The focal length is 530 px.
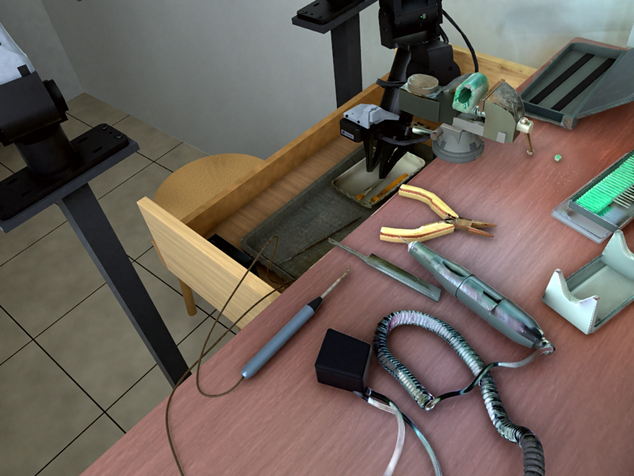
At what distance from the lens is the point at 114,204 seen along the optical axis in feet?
6.863

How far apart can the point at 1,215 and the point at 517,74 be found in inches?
31.44

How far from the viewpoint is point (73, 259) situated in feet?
6.253

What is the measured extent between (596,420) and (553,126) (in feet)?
1.352

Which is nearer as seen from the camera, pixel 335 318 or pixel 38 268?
pixel 335 318

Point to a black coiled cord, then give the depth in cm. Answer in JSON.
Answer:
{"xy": [407, 380], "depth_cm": 46.4}

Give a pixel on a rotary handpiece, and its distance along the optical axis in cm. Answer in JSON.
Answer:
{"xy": [522, 327], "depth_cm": 47.1}

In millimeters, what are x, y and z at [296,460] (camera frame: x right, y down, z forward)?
(-17, 184, 439)

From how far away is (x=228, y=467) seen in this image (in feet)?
1.447

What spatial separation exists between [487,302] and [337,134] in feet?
1.959

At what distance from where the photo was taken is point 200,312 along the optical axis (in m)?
1.685

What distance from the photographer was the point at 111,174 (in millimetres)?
2230

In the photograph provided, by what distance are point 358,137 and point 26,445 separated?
1.282 m

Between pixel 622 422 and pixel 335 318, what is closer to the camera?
pixel 622 422

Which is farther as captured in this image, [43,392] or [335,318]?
[43,392]

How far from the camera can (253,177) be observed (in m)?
0.895

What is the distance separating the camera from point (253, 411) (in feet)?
1.550

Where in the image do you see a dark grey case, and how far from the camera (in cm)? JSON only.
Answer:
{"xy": [611, 75], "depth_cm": 73.0}

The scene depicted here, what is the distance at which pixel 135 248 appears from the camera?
1.913 meters

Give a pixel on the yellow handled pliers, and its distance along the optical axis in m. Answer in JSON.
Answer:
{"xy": [444, 209], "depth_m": 0.608}

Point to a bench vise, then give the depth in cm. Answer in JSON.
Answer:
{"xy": [463, 150], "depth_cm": 66.7}

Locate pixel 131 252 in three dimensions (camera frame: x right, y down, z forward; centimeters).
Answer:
(-66.5, 5.2, 190.0)
